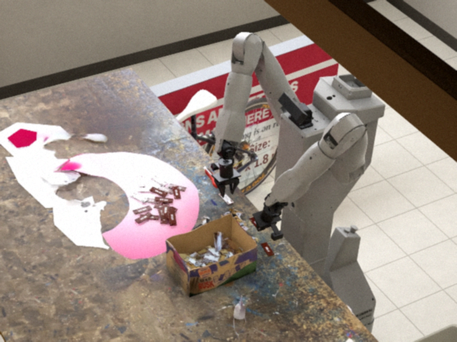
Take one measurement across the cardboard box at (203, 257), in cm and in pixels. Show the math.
Actual span: about 35.4 cm
Edges: (170, 271), (253, 238)
Span in pixels = sqrt((253 - 170)^2 + (271 - 238)^2) = 89 px
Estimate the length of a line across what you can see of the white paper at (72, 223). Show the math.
Actual span: about 18.5 cm
Edges: (55, 225), (100, 222)
Span in pixels = sqrt((100 - 55)^2 + (225 - 222)^2) = 45 px
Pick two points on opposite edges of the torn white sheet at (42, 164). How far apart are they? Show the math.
Actual span: about 24.8 cm
Edges: (12, 171), (67, 159)
Span in pixels = sqrt((67 - 12)^2 + (171 - 159)^2) = 56 px
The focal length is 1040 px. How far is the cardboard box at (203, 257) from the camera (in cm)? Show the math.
Distance = focal length * actual span / span in pixels = 1040 * 35.4 / 89 = 413.7 cm
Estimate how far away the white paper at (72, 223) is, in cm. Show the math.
Distance = focal length * actual span / span in pixels = 1040 * 18.5 / 45 = 427.6 cm
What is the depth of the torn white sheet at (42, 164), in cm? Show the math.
Distance = focal length * actual span / span in pixels = 1040 * 24.8 / 56 = 460.6 cm
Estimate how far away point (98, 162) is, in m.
4.648
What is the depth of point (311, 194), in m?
4.421
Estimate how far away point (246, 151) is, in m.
5.738
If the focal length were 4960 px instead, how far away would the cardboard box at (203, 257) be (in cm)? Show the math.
Distance = focal length * actual span / span in pixels = 4960 * 35.4 / 89 = 1972.9 cm
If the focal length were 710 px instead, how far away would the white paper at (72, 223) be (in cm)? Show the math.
Distance = focal length * actual span / span in pixels = 710 * 18.5 / 45 = 291.9 cm
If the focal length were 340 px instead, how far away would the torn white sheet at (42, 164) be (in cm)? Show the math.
Distance = focal length * actual span / span in pixels = 340 * 24.8 / 56 = 150.6 cm
